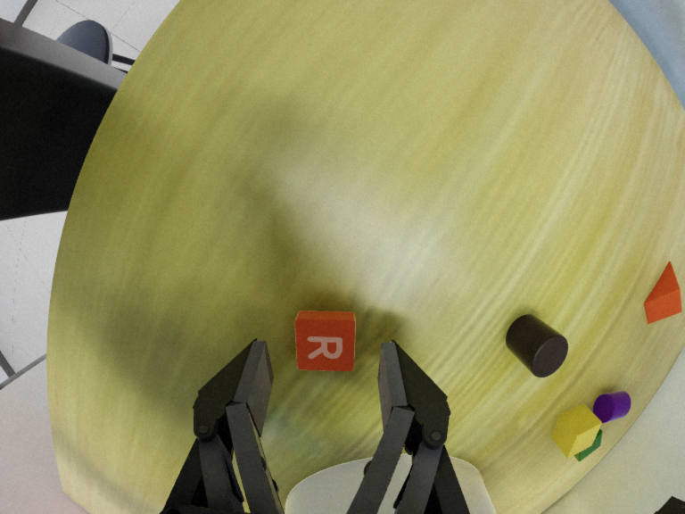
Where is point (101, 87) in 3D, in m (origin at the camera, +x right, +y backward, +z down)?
(-0.218, -0.171, -0.154)

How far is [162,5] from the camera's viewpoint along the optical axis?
706 millimetres

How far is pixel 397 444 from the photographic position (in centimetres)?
8.3

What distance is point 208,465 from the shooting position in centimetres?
7.6

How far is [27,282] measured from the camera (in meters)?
0.943

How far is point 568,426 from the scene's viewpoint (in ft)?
0.537

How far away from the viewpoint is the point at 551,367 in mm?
130

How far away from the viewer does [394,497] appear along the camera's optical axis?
5.70 inches

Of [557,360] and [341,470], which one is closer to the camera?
[557,360]

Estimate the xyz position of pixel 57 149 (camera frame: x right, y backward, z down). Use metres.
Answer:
(-0.255, -0.163, -0.096)

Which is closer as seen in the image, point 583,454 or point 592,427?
point 592,427

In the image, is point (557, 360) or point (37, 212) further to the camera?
point (37, 212)

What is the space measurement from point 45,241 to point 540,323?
1720 millimetres

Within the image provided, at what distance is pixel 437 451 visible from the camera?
0.272ft

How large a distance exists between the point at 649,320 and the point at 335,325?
0.288m

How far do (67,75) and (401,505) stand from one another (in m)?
0.328
